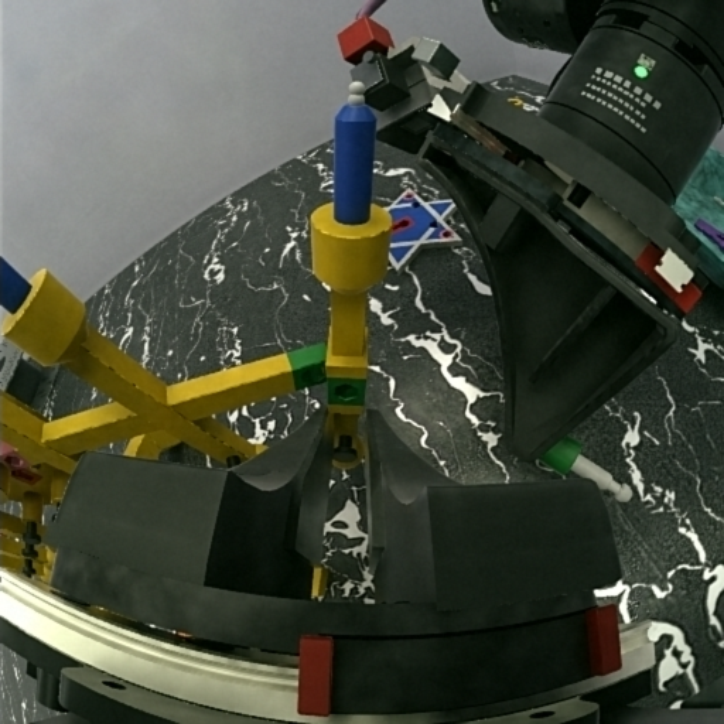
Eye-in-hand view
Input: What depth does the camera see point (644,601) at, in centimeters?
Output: 11.5 cm
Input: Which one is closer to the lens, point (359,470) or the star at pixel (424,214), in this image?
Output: point (359,470)
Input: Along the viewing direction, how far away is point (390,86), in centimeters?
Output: 11.8 cm
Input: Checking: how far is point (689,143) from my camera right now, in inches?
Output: 2.6 in
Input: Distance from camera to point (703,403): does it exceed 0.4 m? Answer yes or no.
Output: no
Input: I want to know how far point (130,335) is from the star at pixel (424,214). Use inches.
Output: 13.1 in
